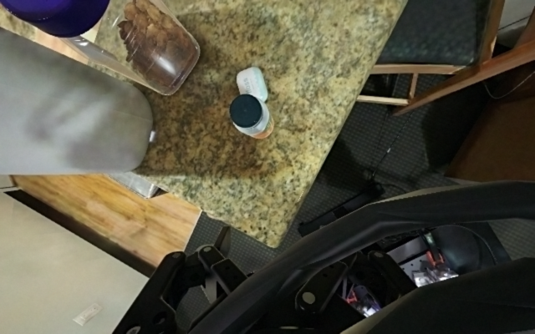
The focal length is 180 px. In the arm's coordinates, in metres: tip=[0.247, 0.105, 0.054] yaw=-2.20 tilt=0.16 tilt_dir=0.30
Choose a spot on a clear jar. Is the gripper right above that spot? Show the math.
Clear jar: at (145, 36)
Where the gripper would land: (281, 196)
Offset right in the picture ≈ -0.166 m
Offset up in the picture ≈ 0.222 m
Picture right, in the arm's axes = (cos(yaw), sin(yaw)) = (cos(-2.20), sin(-2.20)) = (-0.589, -0.808)
Picture up, in the arm's axes = (-sin(yaw), cos(yaw)) = (0.808, -0.589)
Move = offset right * picture right + offset up * picture up = -0.166 * (-0.589, -0.808) + 0.222 * (0.808, -0.589) = (0.277, 0.003) m
New position = tip + move = (0.247, 0.105) + (0.277, 0.003) = (0.524, 0.108) m
Distance to move = sqrt(0.277^2 + 0.003^2) = 0.277 m
Lined up (within 0.02 m)? 0.277 >= 0.02, so no
